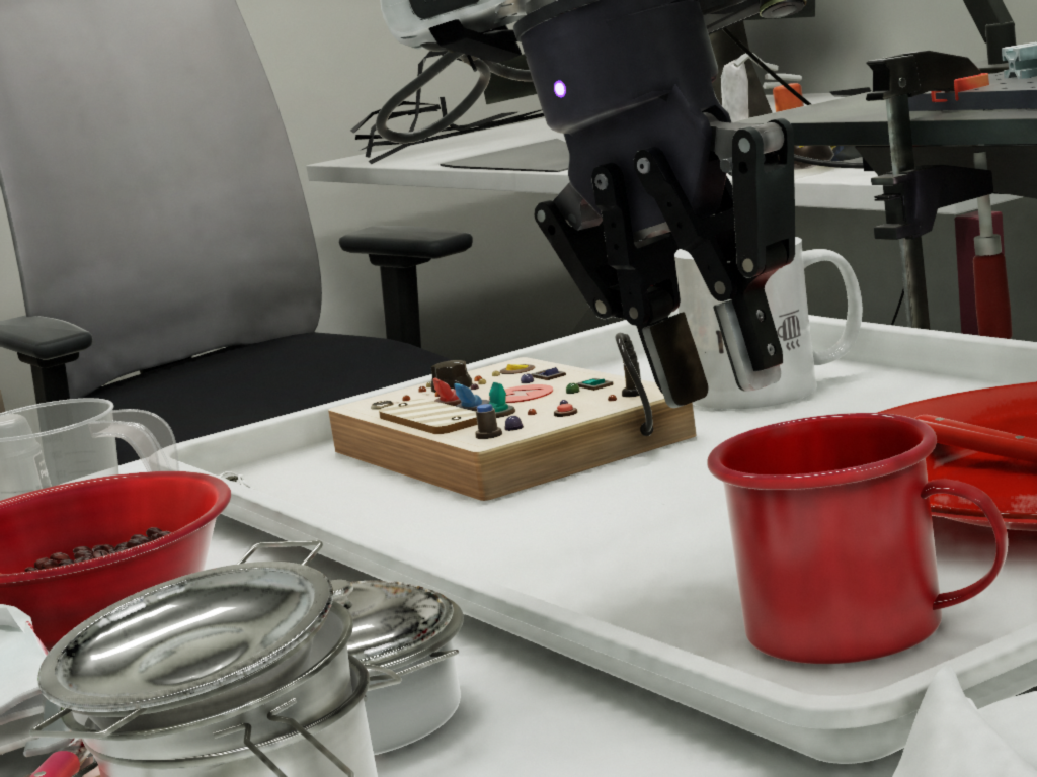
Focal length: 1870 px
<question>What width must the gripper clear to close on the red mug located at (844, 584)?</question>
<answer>Approximately 10.3 cm</answer>
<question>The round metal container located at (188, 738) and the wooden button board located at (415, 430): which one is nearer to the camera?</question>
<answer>The round metal container</answer>
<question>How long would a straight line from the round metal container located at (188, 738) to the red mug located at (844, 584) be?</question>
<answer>Approximately 27.2 cm</answer>
